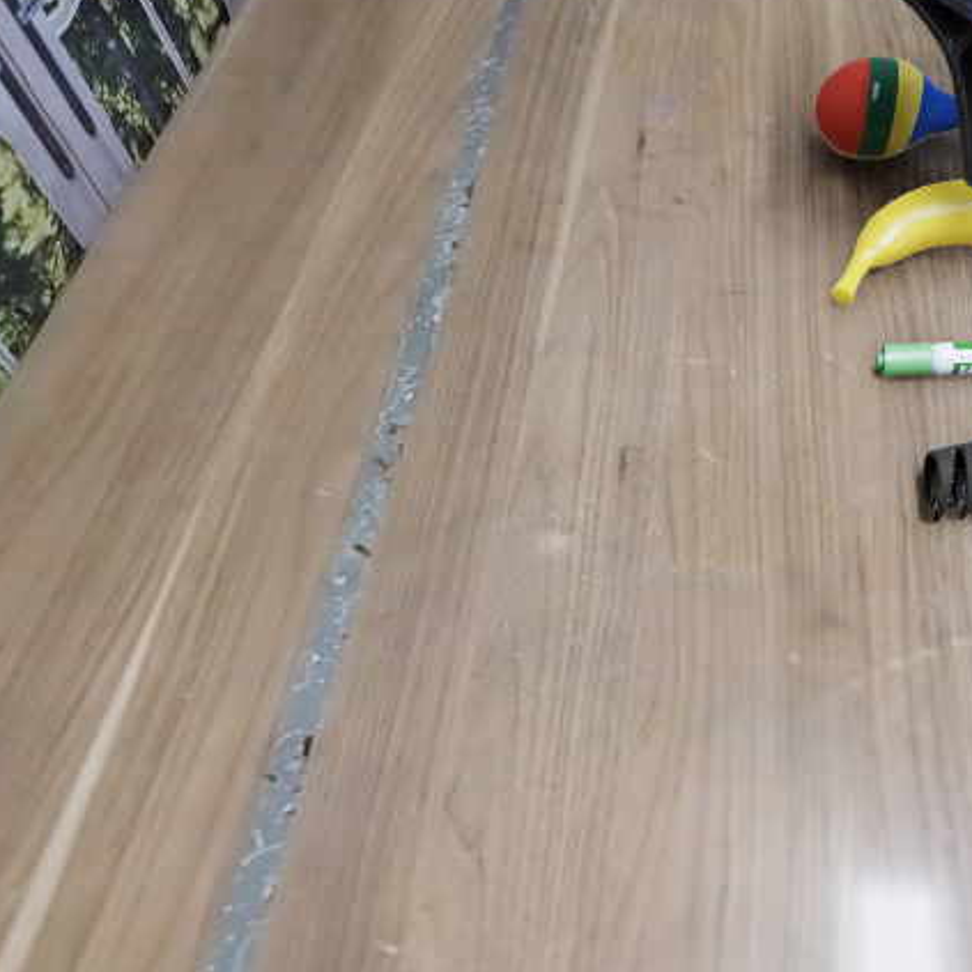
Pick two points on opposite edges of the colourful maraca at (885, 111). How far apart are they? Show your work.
Real size ~ 6.0 cm
Opposite edges: (862, 57), (902, 151)
Apparent size = sqrt((902 - 862)**2 + (151 - 57)**2) = 102 px
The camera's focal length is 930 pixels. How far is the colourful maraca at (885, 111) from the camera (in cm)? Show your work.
Distance from the camera = focal length * real size / apparent size = 930 * 6.0 / 102 = 54.7 cm
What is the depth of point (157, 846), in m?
0.41
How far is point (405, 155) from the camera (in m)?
0.67
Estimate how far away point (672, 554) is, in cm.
46.4
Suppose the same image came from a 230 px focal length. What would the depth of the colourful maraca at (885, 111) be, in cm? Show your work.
Distance from the camera = focal length * real size / apparent size = 230 * 6.0 / 102 = 13.5 cm
